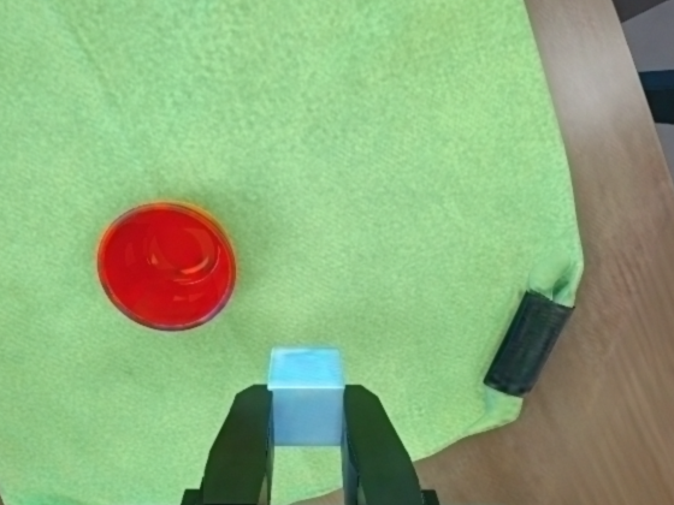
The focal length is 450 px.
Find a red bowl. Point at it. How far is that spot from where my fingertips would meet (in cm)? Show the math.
Where the fingertips would meet: pixel (306, 414), depth: about 14.7 cm
Red bowl: pixel (176, 244), depth: about 17.8 cm
Ahead = object depth - fingertip depth = 17.8 - 14.7 = 3.1 cm
Right of the fingertips: about -5.1 cm
Down from the fingertips: about -5.5 cm
Distance = sqrt(ahead^2 + right^2 + down^2) = sqrt(3.1^2 + (-5.1)^2 + (-5.5)^2) = 8.1 cm
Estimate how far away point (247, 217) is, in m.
0.178
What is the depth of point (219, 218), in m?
0.178
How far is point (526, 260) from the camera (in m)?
0.185
